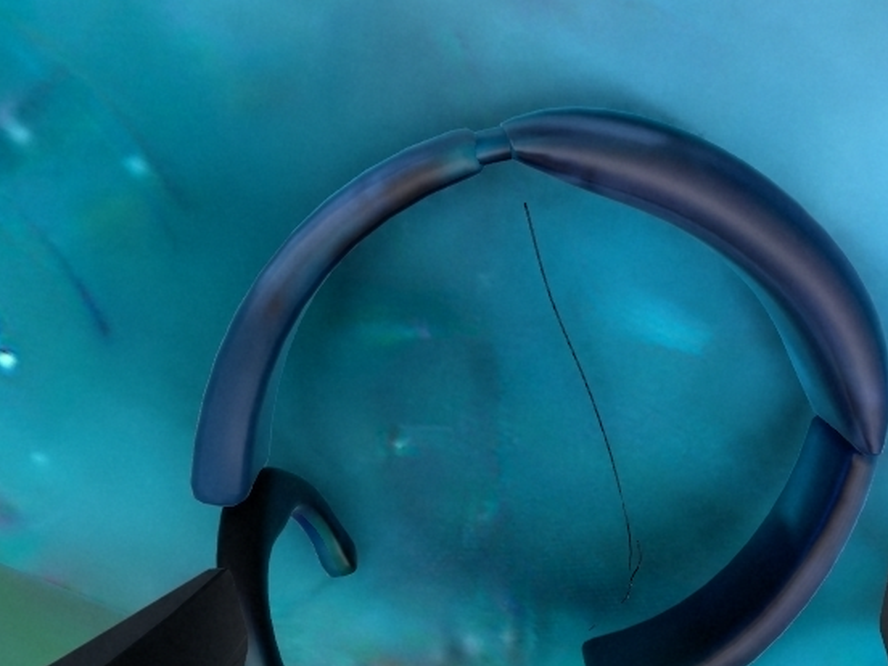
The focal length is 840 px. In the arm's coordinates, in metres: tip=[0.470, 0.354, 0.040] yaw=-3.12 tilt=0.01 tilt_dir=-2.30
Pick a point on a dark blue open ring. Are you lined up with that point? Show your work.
Dark blue open ring: pixel (237, 398)
Where the gripper would land: (543, 293)
Gap right in the picture ≈ -0.068 m
Gap up in the picture ≈ -0.005 m
Picture right, in the arm's axes = (cos(yaw), sin(yaw)) = (cos(-3.12), sin(-3.12)) = (-1.000, -0.022)
Picture up, in the arm's axes = (-sin(yaw), cos(yaw)) = (0.022, -1.000)
Move = gap right × picture right + gap up × picture up = -0.068 × (-1.000, -0.022) + (-0.005) × (0.022, -1.000) = (0.068, 0.006) m
New position = tip + move = (0.470, 0.354) + (0.068, 0.006) = (0.538, 0.360) m
Distance to move = √(0.068² + 0.006²) = 0.068 m
Lined up (within 0.02 m)? 0.068 ≥ 0.02, so no
